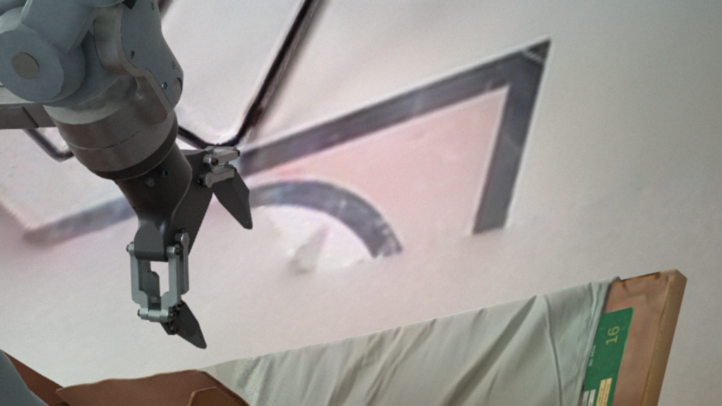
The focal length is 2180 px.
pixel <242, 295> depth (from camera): 3.09m.
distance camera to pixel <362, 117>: 3.12m.
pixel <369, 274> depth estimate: 2.89m.
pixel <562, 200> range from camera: 2.68m.
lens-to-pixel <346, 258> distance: 2.95m.
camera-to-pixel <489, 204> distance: 2.78m.
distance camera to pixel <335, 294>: 2.92m.
